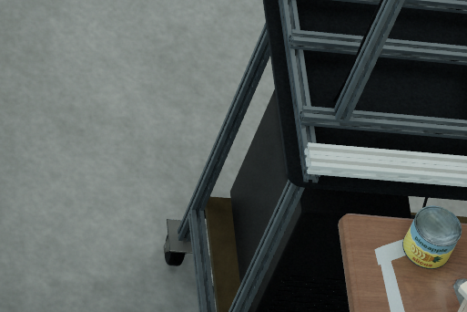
Query: Give your best guess for how wide the can at <445, 231> is.
Result: 0.06 metres
Query: What's the camera's distance to the can at <445, 231>?
Result: 4.48 metres
